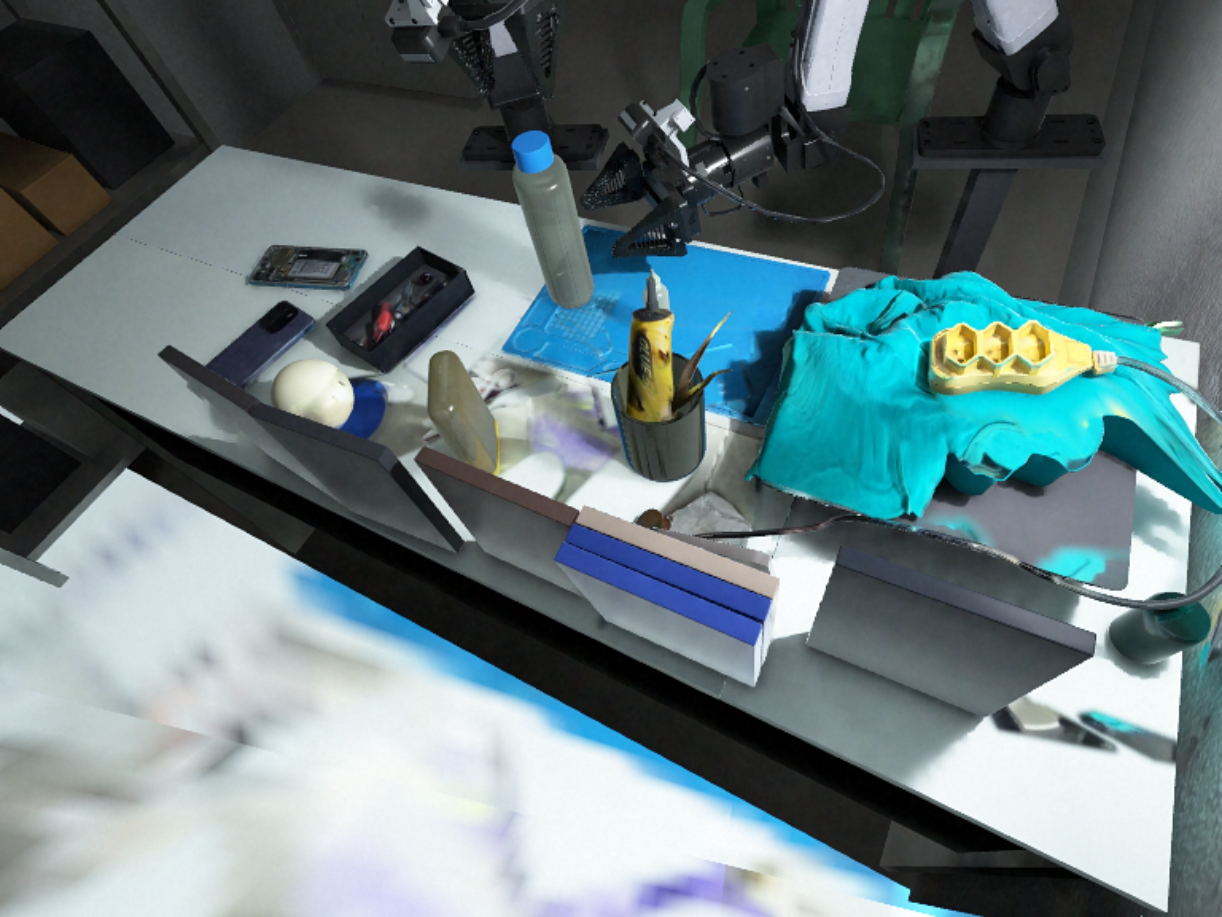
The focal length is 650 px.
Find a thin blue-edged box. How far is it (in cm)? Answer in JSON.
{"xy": [696, 637], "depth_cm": 42.8}
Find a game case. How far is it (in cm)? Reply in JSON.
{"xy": [949, 661], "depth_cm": 42.5}
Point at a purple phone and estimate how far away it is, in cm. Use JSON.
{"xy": [276, 336], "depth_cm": 81.0}
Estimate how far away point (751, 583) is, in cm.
38.6
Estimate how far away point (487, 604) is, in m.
0.846
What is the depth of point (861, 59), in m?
1.552
